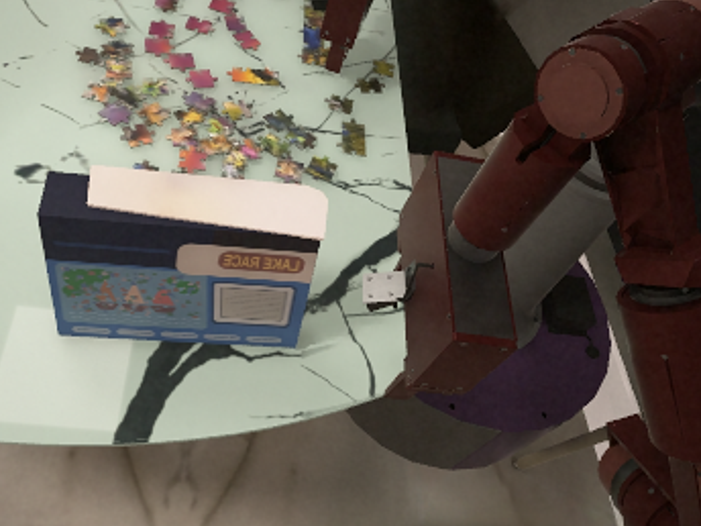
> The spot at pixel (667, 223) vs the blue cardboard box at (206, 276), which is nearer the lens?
The spot at pixel (667, 223) is the nearer one.
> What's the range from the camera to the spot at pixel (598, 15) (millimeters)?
About 1130 mm.
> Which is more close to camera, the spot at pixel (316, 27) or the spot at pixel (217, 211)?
Going with the spot at pixel (217, 211).
